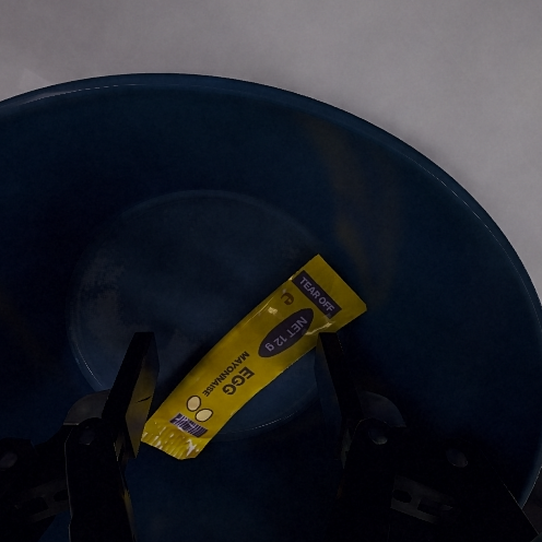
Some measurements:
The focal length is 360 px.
From where the camera stands, is point x=37, y=459 or the yellow packet at x=297, y=325 closer? Reply in plain English. -> Point x=37, y=459, I think.
Give me the direct distance from point x=355, y=252 to the yellow packet at x=297, y=325. [cm] Reply in plain English. -> About 3.6 cm, straight-line.
the camera and point x=355, y=252 less than 5 cm apart? (yes/no) -> No
does point x=532, y=48 sit further than 30 cm away from the lens
(yes/no) -> No
What's the z-distance of point x=333, y=282 from the camera in cm? Reply in plain English. -> Maybe 13.5 cm.
If you measured from the camera, would point x=467, y=60 or point x=20, y=519 be closer? Reply in plain English. -> Point x=20, y=519, I think.
